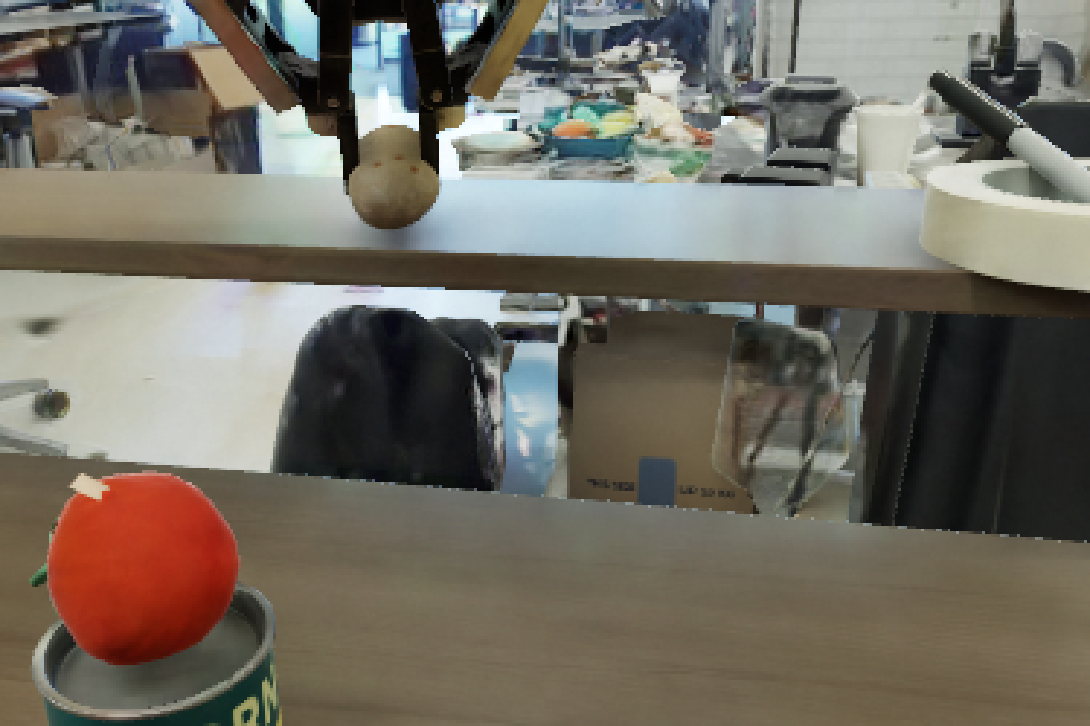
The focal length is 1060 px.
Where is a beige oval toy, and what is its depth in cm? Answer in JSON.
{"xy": [382, 169], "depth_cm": 41.7}
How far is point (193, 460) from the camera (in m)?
2.12
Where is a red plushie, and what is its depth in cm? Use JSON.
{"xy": [149, 538], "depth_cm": 26.8}
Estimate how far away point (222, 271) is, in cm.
42.7
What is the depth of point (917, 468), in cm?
114.3
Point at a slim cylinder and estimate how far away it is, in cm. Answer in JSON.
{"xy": [1036, 155], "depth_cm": 39.8}
